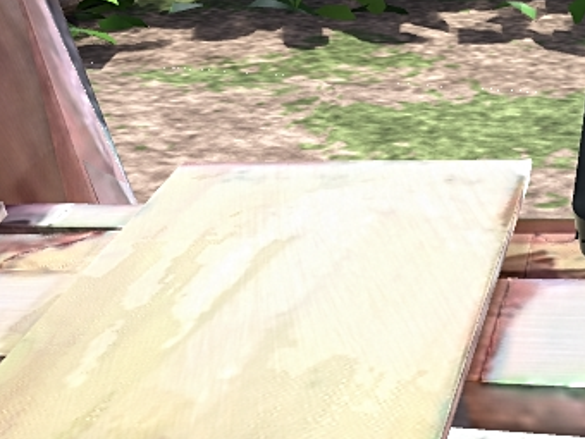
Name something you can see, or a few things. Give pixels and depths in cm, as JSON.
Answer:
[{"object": "pale board", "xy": [240, 345], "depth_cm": 43.8}]

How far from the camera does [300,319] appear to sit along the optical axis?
447 millimetres

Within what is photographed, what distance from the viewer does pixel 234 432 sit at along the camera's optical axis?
1.220 ft

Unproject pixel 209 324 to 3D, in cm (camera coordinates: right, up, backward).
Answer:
(-4.2, -5.5, -46.5)

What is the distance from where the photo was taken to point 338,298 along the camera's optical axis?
0.457 meters

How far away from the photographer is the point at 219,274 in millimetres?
517

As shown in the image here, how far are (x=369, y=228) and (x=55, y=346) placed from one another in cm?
18.6

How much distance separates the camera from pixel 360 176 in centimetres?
61.0

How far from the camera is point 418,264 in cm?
47.1

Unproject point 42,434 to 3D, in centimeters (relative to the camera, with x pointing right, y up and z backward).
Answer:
(-11.0, -9.6, -40.7)

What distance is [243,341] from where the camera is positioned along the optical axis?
0.440 meters

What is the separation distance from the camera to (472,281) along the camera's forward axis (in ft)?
1.444

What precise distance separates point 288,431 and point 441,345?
8.1 centimetres
